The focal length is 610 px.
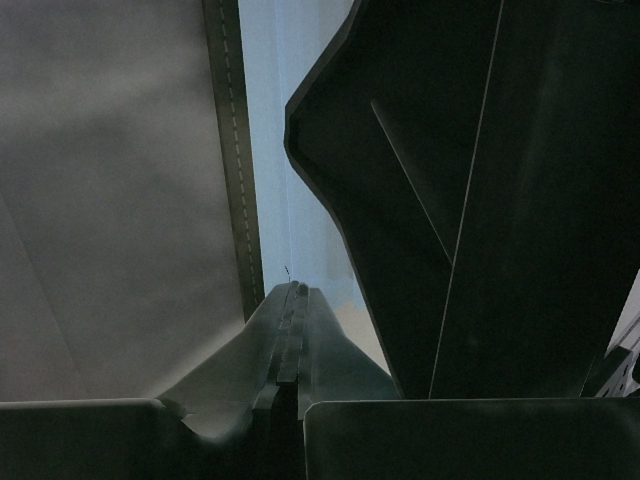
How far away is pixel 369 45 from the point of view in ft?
0.31

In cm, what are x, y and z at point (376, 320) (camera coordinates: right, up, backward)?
(0.8, -1.1, -8.4)

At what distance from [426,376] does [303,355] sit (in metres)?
0.03

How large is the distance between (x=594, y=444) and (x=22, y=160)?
102mm

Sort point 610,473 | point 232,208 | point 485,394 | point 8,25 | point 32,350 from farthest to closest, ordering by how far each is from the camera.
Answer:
point 232,208 → point 32,350 → point 8,25 → point 485,394 → point 610,473

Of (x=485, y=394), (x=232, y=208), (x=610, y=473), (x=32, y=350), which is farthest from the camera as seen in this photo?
(x=232, y=208)

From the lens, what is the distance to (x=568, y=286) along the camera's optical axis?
0.06 m

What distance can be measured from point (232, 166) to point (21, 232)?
46 mm

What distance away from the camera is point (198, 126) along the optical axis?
0.423 ft

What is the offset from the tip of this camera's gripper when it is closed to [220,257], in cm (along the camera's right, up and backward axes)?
(-1.9, 0.5, 0.0)

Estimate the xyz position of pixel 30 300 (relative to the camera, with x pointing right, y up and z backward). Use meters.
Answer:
(-0.054, -0.011, -0.116)

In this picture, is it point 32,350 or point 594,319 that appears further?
point 32,350

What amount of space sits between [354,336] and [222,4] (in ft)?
0.37

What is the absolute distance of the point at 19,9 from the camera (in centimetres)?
9.8

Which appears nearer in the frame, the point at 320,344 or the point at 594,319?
the point at 594,319

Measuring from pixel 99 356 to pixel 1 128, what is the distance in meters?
0.05

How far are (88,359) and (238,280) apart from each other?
4.0 cm

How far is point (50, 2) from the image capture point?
10.1cm

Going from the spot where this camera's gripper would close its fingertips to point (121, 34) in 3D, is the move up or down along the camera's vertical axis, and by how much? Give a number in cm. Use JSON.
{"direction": "up", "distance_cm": 4.6}

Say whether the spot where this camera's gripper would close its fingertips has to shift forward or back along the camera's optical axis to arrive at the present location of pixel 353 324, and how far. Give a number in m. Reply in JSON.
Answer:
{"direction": "forward", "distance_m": 0.050}

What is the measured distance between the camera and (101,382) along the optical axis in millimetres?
134

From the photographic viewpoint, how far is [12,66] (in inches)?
3.93

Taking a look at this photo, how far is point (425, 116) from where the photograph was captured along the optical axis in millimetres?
88

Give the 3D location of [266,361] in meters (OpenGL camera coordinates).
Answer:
(-0.008, -0.019, -0.097)

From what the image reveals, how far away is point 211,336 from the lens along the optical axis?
0.501 feet

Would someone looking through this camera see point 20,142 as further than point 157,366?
No

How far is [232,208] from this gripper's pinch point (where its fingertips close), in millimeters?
23
